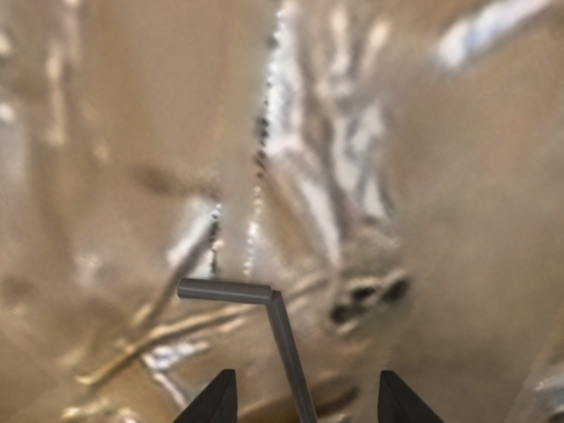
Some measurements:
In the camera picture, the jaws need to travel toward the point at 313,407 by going down.
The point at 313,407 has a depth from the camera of eleven centimetres.
